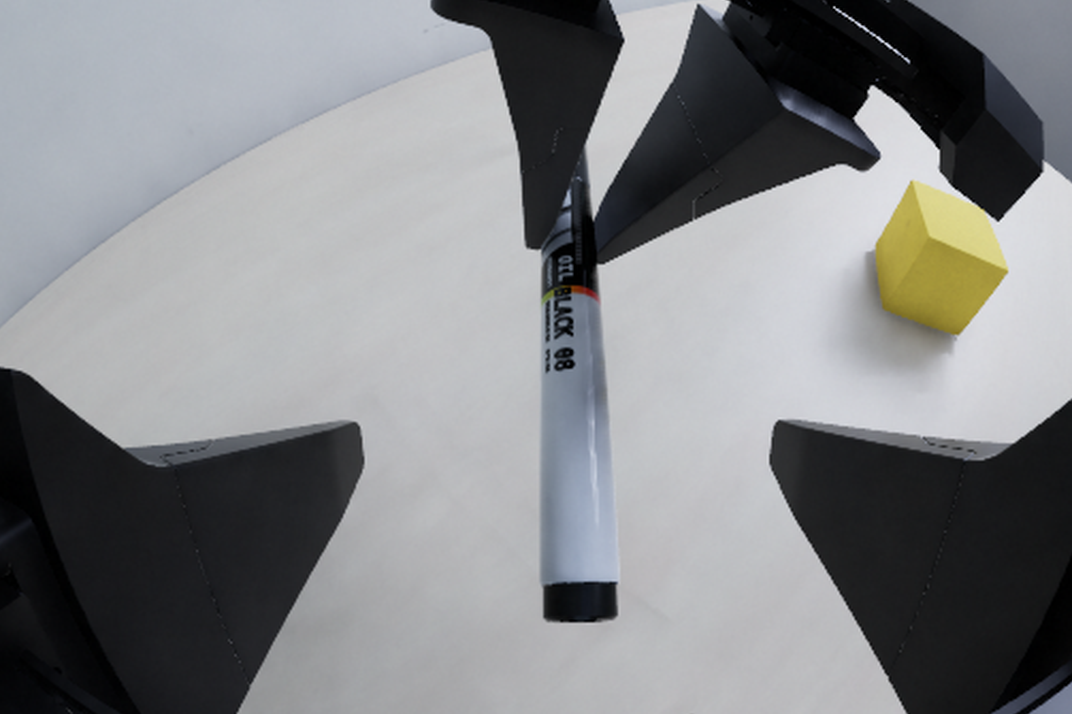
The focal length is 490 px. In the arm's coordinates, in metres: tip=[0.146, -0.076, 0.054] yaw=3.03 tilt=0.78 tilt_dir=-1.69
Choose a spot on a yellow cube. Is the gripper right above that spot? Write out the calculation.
Yellow cube: at (938, 258)
Where the gripper would land: (568, 463)
Gap right in the picture ~ 0.201 m
Gap up in the picture ~ 0.111 m
Picture right, in the arm's axes = (cos(yaw), sin(yaw)) = (cos(3.03), sin(3.03)) = (-0.994, 0.111)
Picture up, in the arm's axes = (-sin(yaw), cos(yaw)) = (-0.111, -0.994)
Move = gap right * picture right + gap up * picture up = 0.201 * (-0.994, 0.111) + 0.111 * (-0.111, -0.994) = (-0.212, -0.088) m
New position = tip + move = (0.146, -0.076) + (-0.212, -0.088) = (-0.066, -0.164) m
Distance to move = sqrt((-0.212)**2 + (-0.088)**2) = 0.230 m
Lined up (within 0.02 m)? 0.230 >= 0.02, so no
